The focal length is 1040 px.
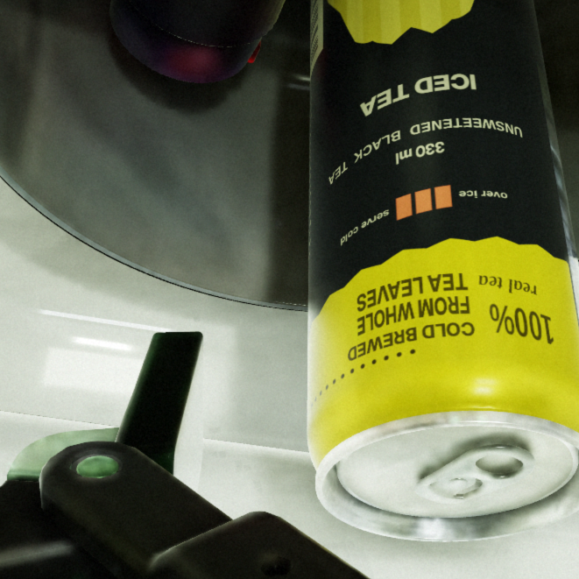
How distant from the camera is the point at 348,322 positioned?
0.19m

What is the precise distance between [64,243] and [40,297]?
1.9cm

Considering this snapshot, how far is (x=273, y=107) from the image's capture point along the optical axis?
0.30 meters

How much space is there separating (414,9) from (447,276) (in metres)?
0.07

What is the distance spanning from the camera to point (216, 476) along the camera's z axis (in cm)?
23.4

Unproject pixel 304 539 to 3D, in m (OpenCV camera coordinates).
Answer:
(0.001, 0.022, 0.092)

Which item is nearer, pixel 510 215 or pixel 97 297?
pixel 510 215

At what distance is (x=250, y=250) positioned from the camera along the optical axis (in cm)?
26.8

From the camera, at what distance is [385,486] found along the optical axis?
0.20 meters

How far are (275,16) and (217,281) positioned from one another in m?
0.07

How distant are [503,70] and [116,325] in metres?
0.13

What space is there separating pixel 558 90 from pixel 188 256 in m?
0.11

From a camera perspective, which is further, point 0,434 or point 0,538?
point 0,434

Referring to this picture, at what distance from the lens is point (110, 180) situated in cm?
25.4

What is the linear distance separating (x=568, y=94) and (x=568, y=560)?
119mm

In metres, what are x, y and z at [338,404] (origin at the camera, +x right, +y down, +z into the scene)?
(0.009, 0.021, 0.186)

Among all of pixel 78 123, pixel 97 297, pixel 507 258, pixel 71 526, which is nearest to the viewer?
pixel 71 526

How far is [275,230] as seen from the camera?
0.898 ft

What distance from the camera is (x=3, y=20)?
9.08 inches

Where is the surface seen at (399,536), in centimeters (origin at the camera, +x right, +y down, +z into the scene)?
(2.3, 5.1, 21.3)

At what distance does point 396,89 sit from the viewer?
0.707ft

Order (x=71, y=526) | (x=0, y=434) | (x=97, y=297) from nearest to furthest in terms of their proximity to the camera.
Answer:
(x=71, y=526) → (x=0, y=434) → (x=97, y=297)
